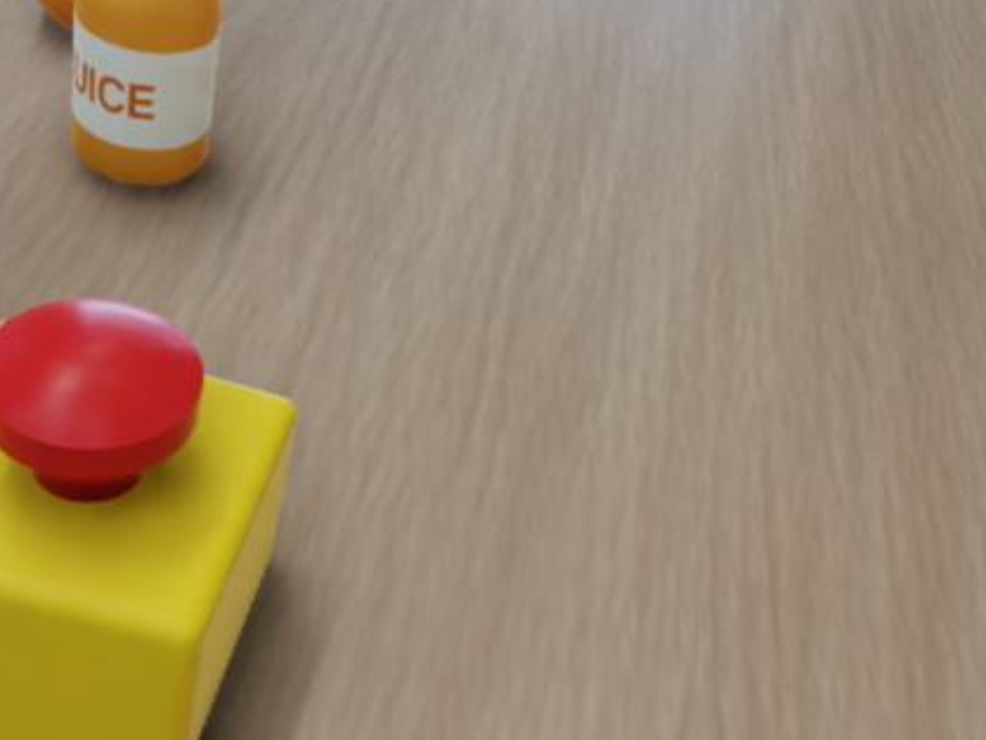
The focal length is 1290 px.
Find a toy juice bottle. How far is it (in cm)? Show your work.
Pixel: (128, 39)
Edge pixels: (73, 83), (214, 85)
Size in pixels = √((214 - 73)² + (85 - 83)²) = 141 px
Physical size ≈ 4.1 cm
Depth = focal length · physical size / size in pixels = 1290 · 4.1 / 141 = 37.5 cm
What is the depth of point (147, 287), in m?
0.377
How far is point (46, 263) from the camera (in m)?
0.374
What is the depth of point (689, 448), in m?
0.386
